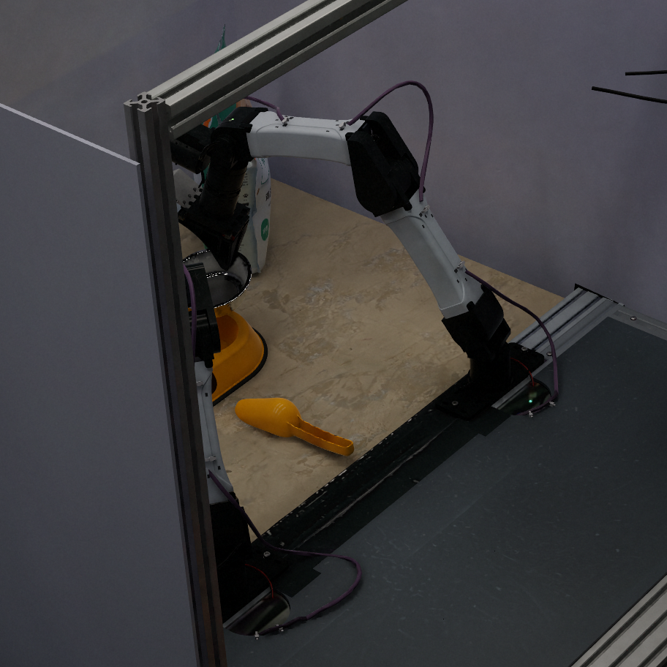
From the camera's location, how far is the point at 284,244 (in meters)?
3.743

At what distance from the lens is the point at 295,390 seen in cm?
339.9

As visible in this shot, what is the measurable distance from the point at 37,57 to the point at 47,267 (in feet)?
4.074

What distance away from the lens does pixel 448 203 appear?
3700 mm

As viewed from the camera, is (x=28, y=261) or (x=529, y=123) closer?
(x=28, y=261)

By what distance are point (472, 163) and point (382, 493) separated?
0.700 metres

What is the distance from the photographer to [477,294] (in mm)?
3293

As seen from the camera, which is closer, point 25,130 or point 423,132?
point 25,130

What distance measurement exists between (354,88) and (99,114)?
0.438 meters

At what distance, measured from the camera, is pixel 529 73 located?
343.1cm

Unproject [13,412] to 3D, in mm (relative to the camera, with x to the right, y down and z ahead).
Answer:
(-371, 91, 2518)

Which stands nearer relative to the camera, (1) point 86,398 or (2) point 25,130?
(2) point 25,130

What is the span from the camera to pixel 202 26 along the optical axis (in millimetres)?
3776

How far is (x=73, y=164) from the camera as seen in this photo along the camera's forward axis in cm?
219.5

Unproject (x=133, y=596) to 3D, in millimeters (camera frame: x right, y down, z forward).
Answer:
(-234, 307, 2536)

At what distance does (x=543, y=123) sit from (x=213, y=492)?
35.94 inches

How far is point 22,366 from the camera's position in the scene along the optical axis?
2.455m
